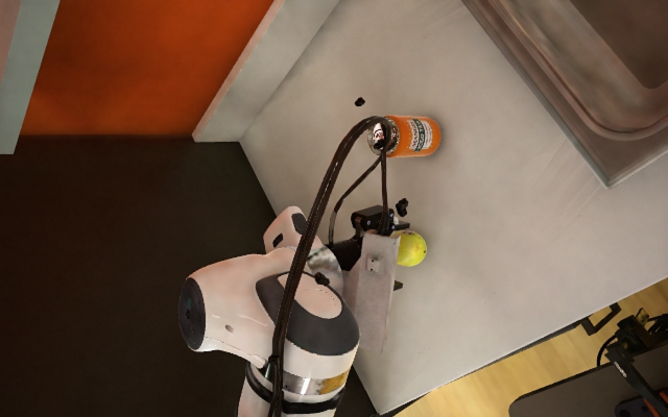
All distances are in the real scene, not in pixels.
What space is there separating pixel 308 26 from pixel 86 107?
381 mm

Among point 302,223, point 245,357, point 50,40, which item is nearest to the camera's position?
point 245,357

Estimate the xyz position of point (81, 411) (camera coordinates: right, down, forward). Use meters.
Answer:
(-0.309, 0.249, 0.623)

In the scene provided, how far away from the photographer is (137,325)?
72.2 cm

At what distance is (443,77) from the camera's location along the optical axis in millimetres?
723

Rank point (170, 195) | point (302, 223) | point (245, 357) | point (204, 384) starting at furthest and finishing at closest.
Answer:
point (170, 195)
point (204, 384)
point (302, 223)
point (245, 357)

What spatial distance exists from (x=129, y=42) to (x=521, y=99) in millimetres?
547

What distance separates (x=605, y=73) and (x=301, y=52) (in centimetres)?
48.9

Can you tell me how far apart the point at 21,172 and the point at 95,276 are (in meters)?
0.194

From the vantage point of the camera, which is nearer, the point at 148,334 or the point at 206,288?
the point at 206,288

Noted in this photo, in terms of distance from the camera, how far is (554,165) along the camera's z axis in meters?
0.630

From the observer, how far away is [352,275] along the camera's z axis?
57.0 cm

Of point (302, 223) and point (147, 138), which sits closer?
point (302, 223)

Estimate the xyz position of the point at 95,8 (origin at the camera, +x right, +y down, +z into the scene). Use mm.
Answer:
(-308, -258, 658)

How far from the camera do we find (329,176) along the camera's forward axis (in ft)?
1.345

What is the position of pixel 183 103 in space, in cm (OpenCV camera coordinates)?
(-26.8, -18.6, 90.4)

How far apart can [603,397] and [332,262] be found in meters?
0.401

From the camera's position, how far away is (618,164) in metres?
0.580

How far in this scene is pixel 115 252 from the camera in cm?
76.5

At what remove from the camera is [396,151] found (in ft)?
2.205

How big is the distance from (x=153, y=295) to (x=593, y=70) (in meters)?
0.697

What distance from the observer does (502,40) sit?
657 millimetres

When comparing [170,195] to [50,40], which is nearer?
[50,40]
